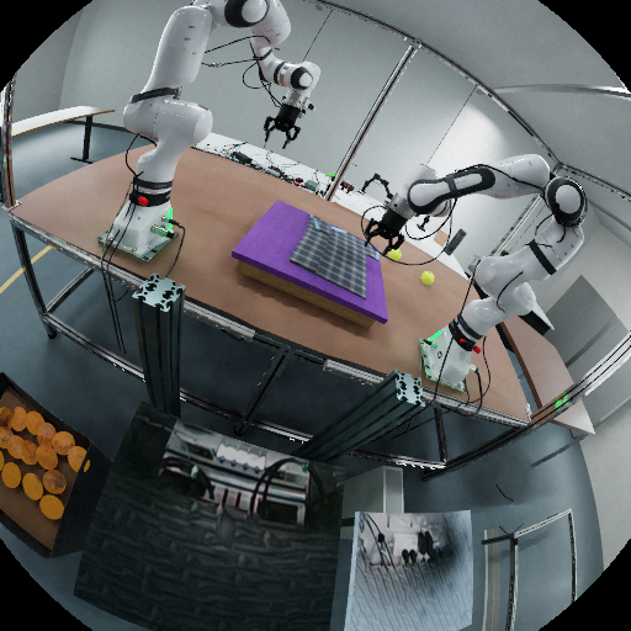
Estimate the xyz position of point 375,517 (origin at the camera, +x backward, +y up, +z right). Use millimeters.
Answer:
(-668, -647, 192)

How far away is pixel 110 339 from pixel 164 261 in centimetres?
87.4

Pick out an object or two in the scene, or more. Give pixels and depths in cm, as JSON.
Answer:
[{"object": "board", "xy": [271, 231], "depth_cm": 82.1}]

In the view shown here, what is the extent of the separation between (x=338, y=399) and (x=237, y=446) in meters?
0.995

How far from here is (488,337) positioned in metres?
1.229

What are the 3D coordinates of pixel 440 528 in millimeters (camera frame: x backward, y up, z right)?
(-692, -795, 468)

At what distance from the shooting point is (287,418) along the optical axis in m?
1.300

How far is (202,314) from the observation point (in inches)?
23.26

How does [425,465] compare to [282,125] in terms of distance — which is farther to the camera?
[425,465]

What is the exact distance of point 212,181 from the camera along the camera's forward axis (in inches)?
43.02

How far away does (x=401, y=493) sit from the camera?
874 millimetres

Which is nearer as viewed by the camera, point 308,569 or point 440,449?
point 308,569

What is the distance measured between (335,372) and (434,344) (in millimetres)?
368

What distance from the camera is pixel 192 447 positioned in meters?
0.538

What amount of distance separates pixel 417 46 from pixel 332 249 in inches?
46.03

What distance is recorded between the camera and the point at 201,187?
3.303ft

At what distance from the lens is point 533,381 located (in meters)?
1.167

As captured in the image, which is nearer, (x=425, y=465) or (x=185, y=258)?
(x=185, y=258)
